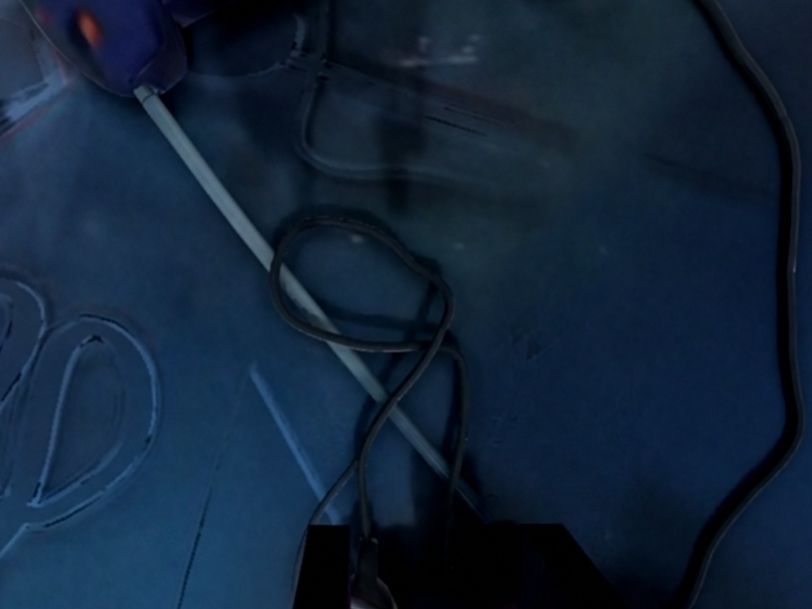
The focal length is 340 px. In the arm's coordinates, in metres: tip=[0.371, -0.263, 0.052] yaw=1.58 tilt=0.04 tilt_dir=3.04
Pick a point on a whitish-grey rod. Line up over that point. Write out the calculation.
Whitish-grey rod: at (221, 192)
Going straight down, the gripper lands at: (391, 407)
Offset right in the picture ≈ -0.071 m
Offset up in the picture ≈ 0.091 m
Picture right, in the arm's axes = (cos(yaw), sin(yaw)) = (cos(1.58), sin(1.58)) = (-0.009, 1.000)
Picture up, in the arm's axes = (-sin(yaw), cos(yaw)) = (-1.000, -0.009)
Move = offset right × picture right + offset up × picture up = -0.071 × (-0.009, 1.000) + 0.091 × (-1.000, -0.009) = (-0.090, -0.072) m
Goal = tip + move = (0.371, -0.263) + (-0.090, -0.072) = (0.281, -0.335) m
Distance to move = √((-0.090)² + (-0.072)²) = 0.115 m
Lined up before the move (within 0.02 m)? 0.115 ≥ 0.02, so no
